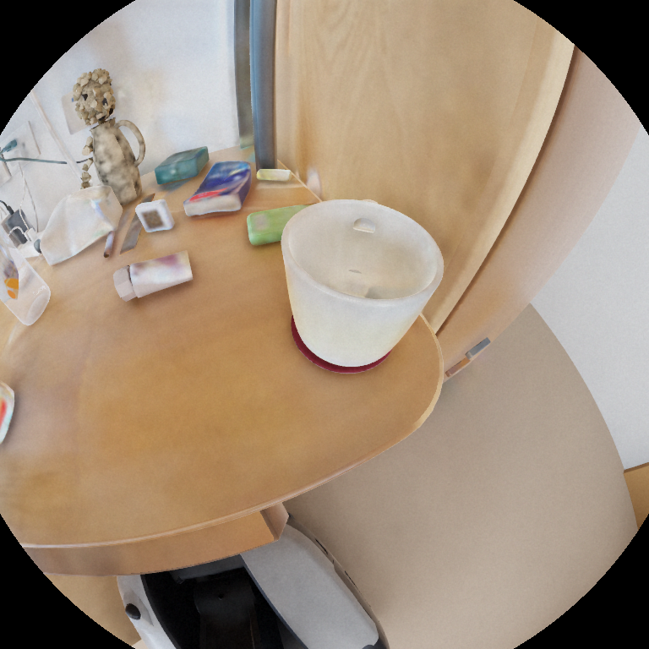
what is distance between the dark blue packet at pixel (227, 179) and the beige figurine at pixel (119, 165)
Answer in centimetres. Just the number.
18.6

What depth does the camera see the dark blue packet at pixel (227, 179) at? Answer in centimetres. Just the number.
29.2

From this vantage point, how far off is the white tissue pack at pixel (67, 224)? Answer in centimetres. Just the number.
21.0

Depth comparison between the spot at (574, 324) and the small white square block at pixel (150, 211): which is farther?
spot at (574, 324)

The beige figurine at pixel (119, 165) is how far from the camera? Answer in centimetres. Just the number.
24.6

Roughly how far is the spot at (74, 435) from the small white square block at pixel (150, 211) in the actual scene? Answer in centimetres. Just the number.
24.7

